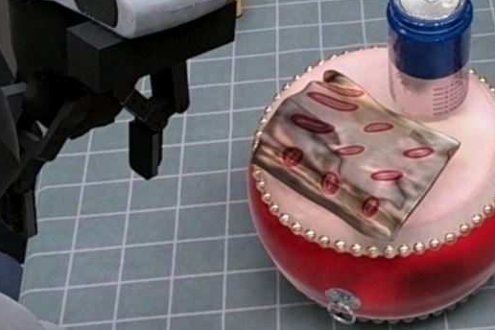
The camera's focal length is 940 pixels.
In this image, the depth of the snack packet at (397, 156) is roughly 0.703 meters.
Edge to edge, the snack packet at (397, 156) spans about 0.132 meters.
